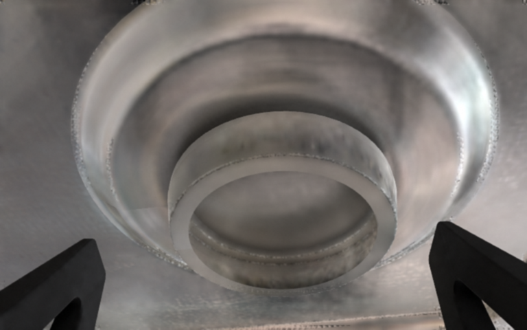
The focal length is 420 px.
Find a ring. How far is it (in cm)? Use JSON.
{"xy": [329, 269], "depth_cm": 14.1}
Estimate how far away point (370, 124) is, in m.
0.111
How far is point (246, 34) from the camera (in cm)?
9.4
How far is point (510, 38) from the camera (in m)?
0.102
